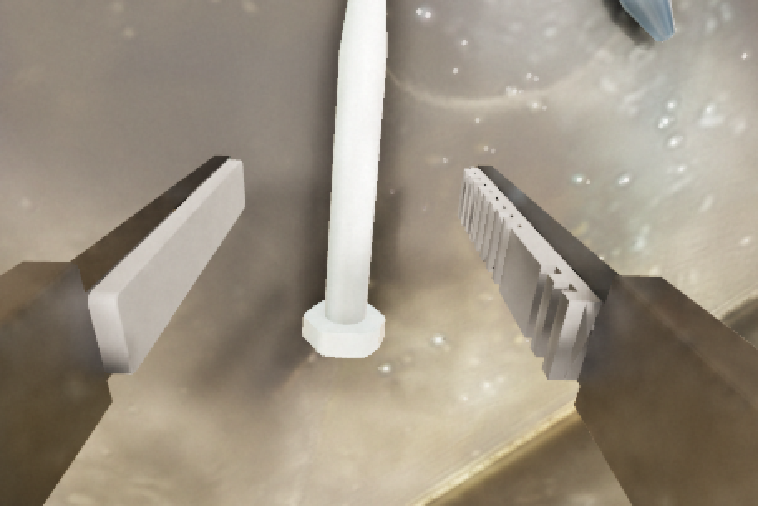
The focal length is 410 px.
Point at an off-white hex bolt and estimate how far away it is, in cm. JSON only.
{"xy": [352, 191], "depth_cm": 15.6}
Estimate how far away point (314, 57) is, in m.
0.162
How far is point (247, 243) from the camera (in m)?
0.183
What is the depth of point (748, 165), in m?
0.181
